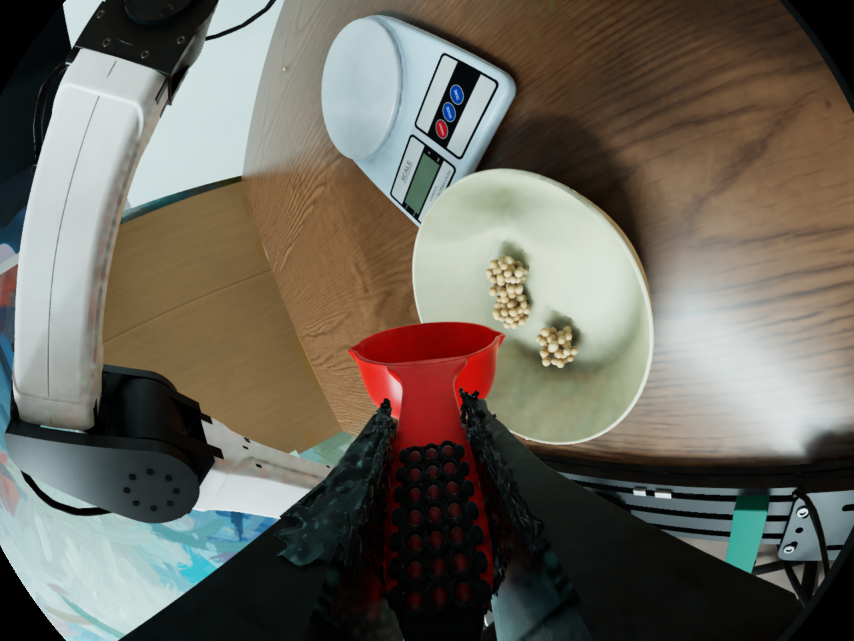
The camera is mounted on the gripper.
Q: Sideways adjustment for the white kitchen scale at (404, 100), in cm?
A: left 0.8cm
Q: Report the white kitchen scale at (404, 100)'s offset above or below the gripper's aim line in the gripper's own frame.
A) up 11.5cm
B) down 11.5cm
A: A) up 11.5cm
Q: Report the distance the white kitchen scale at (404, 100) lies ahead of the fingertips along the gripper's heading.
A) 10.2cm
B) 4.7cm
C) 21.7cm
A: C) 21.7cm
